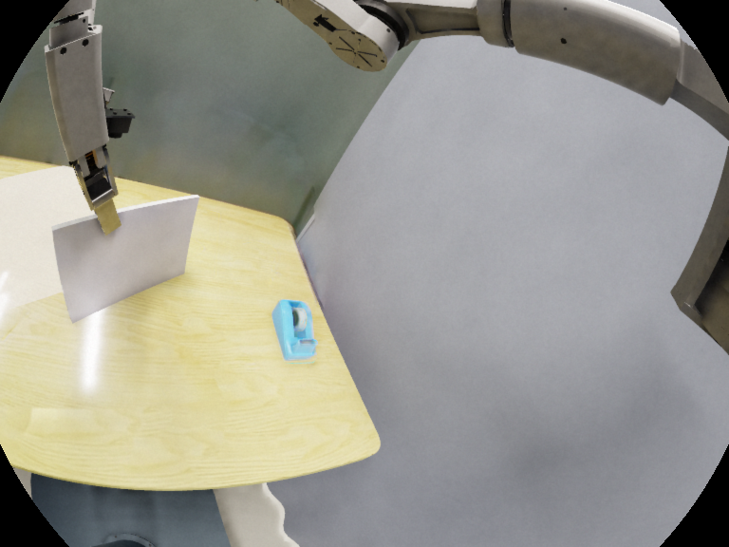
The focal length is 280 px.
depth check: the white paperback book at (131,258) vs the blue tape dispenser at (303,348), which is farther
That's the blue tape dispenser.
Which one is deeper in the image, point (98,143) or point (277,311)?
Point (277,311), I'd say.
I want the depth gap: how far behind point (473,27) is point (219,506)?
456mm farther.
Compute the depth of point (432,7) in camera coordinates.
Somewhere near 137mm.
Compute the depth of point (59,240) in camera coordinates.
Looks like 157mm.
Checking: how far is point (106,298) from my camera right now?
258mm or so.
